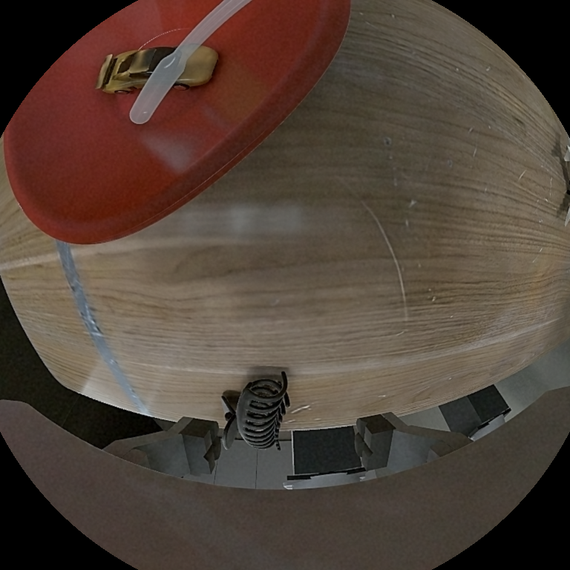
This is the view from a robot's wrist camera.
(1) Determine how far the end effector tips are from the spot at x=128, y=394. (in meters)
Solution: Around 0.227m.
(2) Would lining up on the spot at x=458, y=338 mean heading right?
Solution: Yes.
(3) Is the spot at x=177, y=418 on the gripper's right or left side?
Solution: Left.
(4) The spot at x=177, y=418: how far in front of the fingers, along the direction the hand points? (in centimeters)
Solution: Around 14.4cm.
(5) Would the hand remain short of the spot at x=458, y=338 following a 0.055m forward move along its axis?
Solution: Yes.
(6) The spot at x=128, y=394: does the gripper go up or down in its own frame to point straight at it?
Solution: Down.
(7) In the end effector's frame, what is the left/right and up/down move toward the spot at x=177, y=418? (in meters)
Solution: Left by 0.129m, then down by 0.078m.
